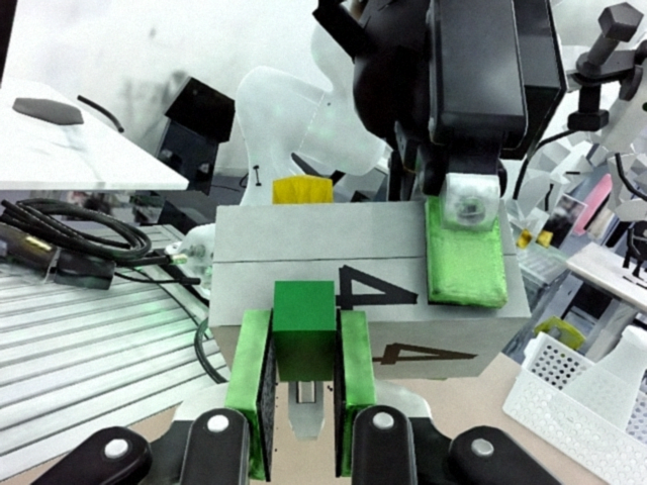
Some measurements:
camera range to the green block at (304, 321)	13.9 centimetres.
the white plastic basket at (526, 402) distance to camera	74.2 centimetres.
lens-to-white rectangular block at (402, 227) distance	18.6 centimetres.
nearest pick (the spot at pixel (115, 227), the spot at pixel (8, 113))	The spot at pixel (115, 227).
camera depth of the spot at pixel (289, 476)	48.2 centimetres.
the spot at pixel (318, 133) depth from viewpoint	86.0 centimetres.
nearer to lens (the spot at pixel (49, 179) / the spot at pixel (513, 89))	The spot at pixel (513, 89).
